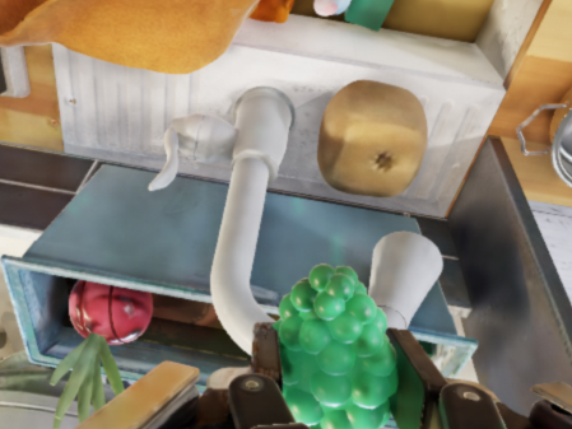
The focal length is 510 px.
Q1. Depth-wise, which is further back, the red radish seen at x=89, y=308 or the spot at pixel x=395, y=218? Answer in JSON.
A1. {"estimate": "spot at pixel x=395, y=218"}

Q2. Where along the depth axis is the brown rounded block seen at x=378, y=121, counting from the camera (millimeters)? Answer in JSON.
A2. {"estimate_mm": 329}

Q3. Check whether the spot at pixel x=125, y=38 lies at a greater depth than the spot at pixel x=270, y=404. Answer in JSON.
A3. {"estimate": true}

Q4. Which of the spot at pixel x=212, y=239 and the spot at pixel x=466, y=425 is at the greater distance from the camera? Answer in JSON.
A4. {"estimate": "spot at pixel x=212, y=239"}

